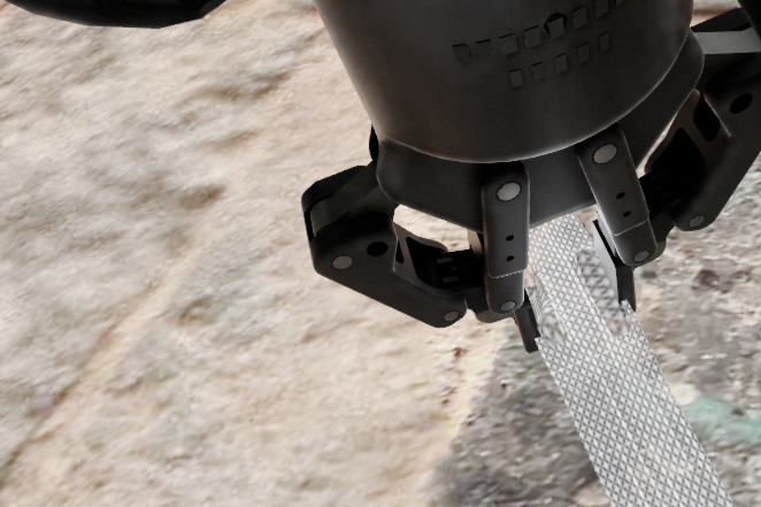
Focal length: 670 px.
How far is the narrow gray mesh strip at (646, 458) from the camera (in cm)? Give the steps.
True size ≈ 3.3 cm
Endpoints: (601, 482), (694, 434)
Apparent size = √((694 − 601)² + (482 − 434)²) = 105 px
Depth = focal length × true size ÷ apparent size = 670 × 3.3 ÷ 105 = 21.1 cm
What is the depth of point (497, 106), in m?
0.120
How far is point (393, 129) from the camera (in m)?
0.138
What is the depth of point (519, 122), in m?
0.123
